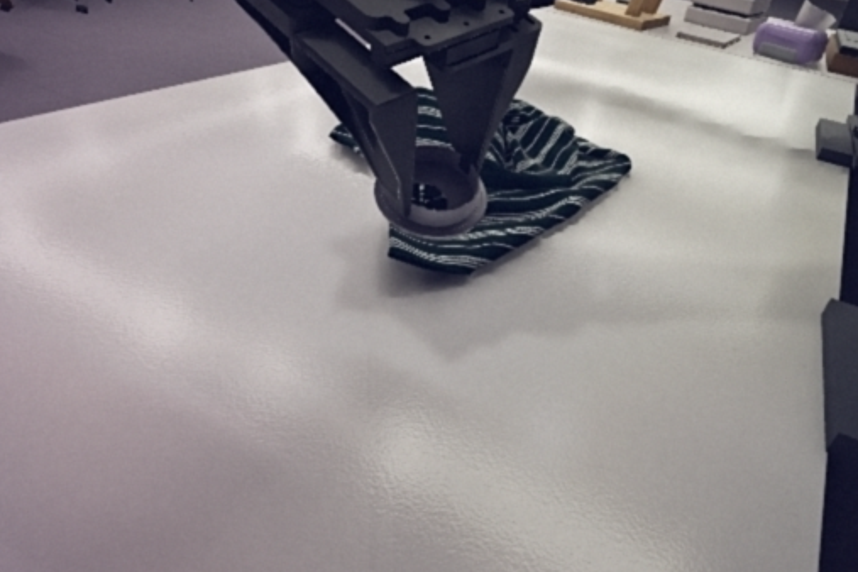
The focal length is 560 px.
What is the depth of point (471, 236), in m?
0.431
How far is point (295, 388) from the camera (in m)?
0.298
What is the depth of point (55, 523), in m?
0.226
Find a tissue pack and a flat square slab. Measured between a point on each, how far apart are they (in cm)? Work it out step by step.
Tissue pack: at (772, 43), depth ≈ 116.1 cm
Flat square slab: at (721, 36), depth ≈ 126.2 cm
Difference across the image ≈ 8.3 cm
Depth difference = 126.2 − 116.1 = 10.1 cm
Total distance = √(difference across the image² + depth difference²) = √(8.3² + 10.1²) = 13.1 cm
